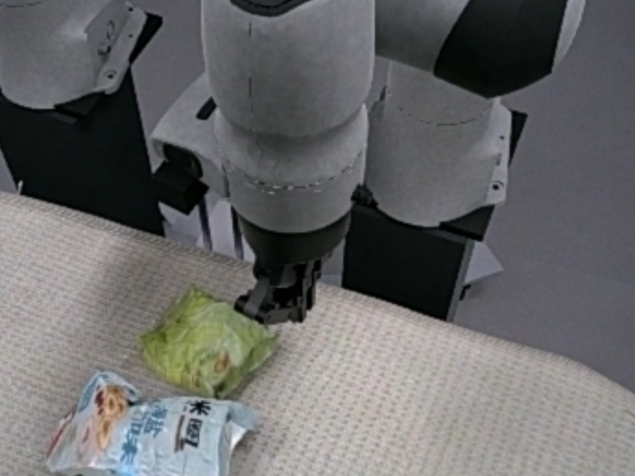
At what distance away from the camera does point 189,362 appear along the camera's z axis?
82.7 centimetres

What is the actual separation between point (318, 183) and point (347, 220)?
84 millimetres

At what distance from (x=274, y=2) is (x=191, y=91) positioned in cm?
17.3

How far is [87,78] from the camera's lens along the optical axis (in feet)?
3.46

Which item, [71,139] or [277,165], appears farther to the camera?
[71,139]

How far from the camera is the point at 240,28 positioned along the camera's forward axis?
1.278 ft

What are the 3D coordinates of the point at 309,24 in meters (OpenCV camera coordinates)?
(-0.004, -0.094, 0.384)

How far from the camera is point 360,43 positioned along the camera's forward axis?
1.352 ft

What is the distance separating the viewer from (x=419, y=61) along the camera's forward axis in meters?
0.48

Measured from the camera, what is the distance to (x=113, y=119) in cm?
114.9

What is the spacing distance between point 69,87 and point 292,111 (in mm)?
707

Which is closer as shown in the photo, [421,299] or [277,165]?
[277,165]

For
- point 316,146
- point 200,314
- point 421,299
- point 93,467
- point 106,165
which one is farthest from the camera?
point 106,165

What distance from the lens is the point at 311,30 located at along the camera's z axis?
386mm

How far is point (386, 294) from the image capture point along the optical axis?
107.7 centimetres

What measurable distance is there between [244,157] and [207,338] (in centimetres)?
39.7

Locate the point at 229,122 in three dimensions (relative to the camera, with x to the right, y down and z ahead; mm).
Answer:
(-46, -60, 452)
